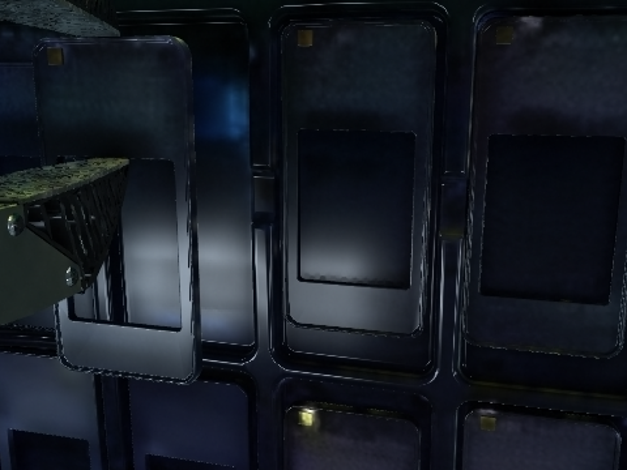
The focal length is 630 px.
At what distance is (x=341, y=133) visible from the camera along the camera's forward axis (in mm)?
217

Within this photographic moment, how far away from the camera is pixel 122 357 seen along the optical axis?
0.687 feet

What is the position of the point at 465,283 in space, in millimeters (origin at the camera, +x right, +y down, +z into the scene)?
(51, 17, 209)

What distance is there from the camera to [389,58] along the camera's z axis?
0.20 meters

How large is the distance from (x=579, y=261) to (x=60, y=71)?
0.573 ft

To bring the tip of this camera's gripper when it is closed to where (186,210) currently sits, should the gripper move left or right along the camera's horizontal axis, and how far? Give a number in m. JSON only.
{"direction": "right", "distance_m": 0.024}

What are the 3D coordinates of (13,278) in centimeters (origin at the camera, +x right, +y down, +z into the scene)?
(-6.0, 0.9, 13.0)

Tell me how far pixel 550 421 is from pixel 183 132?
15.4 centimetres

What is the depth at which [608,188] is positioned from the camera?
0.19 meters

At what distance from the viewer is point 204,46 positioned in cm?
22.6

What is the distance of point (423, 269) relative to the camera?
0.696 ft

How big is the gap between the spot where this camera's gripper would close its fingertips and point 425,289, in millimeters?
119

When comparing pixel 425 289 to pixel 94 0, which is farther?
pixel 425 289

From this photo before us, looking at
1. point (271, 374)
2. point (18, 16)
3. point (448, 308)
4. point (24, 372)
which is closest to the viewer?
point (18, 16)

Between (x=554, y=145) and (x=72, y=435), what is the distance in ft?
0.74

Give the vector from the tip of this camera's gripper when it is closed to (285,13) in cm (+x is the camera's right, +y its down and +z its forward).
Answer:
(5.3, -3.2, 1.4)

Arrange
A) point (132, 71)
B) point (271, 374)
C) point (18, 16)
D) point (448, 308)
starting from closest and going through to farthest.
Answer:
point (18, 16)
point (132, 71)
point (448, 308)
point (271, 374)

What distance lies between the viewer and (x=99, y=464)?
270 mm

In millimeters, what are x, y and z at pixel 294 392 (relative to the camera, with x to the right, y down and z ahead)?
(-7, 60, 241)

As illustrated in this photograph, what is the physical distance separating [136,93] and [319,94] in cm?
6.0

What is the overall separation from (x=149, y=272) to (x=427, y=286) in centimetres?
10.9

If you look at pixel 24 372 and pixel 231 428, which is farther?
pixel 24 372

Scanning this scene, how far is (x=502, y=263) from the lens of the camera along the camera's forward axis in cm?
20.9

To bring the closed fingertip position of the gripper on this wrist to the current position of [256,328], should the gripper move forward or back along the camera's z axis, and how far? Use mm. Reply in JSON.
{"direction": "forward", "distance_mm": 36}

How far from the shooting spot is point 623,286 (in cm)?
19.5

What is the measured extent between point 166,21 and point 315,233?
0.09m

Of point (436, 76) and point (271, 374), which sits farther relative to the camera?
point (271, 374)
